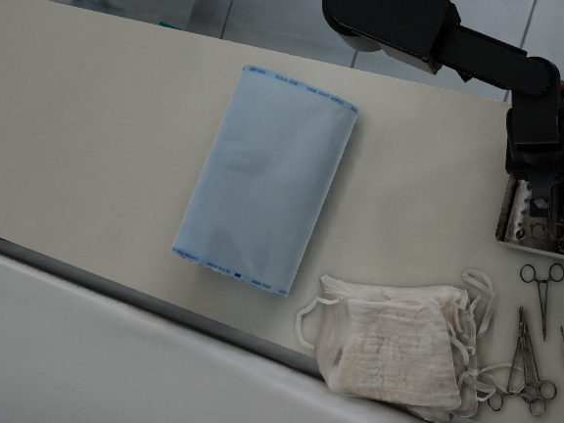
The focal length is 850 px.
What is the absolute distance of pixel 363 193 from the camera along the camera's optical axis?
1443 mm

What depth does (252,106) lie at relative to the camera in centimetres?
140.0

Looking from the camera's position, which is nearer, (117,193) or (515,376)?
(515,376)

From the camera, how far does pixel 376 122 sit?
145.8 centimetres

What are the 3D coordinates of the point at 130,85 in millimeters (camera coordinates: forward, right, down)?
(1672, -295, -246)

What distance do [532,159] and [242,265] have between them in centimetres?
49.0

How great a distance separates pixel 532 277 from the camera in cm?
131.0

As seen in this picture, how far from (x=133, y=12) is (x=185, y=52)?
0.780 meters

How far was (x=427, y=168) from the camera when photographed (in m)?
1.408

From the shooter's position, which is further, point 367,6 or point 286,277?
point 286,277

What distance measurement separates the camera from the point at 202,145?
1584 millimetres

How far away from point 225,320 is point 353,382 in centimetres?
28.6

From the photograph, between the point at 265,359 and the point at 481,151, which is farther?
the point at 265,359

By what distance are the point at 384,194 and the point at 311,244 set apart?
0.152 metres

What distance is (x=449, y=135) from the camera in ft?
4.605

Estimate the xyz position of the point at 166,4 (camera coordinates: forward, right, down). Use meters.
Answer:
(2.467, -0.332, -0.598)

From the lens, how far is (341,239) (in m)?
1.443

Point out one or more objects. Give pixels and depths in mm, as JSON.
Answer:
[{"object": "pointed steel scissors", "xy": [528, 341], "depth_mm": 1289}]
